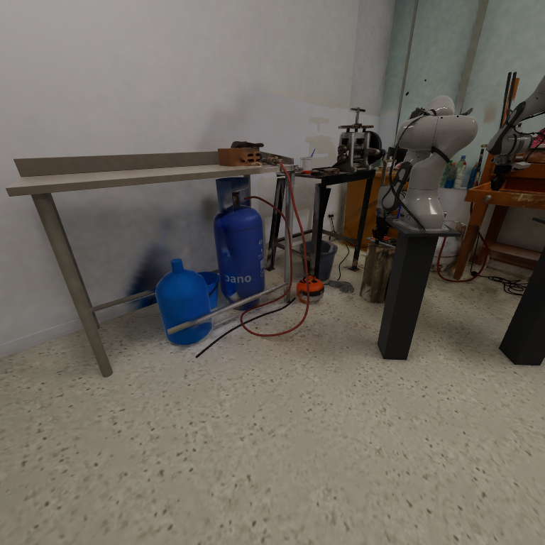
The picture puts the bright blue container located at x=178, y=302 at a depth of 133 centimetres.
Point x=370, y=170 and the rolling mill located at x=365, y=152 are 15 centimetres apart.
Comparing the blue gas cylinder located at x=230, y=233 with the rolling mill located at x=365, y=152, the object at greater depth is the rolling mill.
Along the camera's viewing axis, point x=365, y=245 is 263 centimetres out.
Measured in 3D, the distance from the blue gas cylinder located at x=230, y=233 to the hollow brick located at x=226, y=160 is 40 centimetres.
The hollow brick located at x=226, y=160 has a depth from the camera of 145 centimetres.
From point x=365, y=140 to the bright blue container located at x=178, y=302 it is 166 centimetres.
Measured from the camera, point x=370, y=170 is 186 centimetres away.
